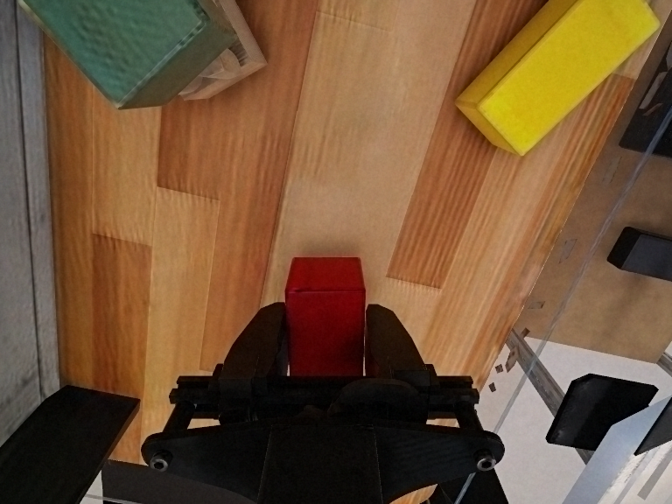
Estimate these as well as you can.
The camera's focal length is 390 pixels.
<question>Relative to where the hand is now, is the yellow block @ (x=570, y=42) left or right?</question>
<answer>right</answer>
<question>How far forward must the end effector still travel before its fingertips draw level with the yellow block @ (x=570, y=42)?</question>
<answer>0.7 centimeters</answer>
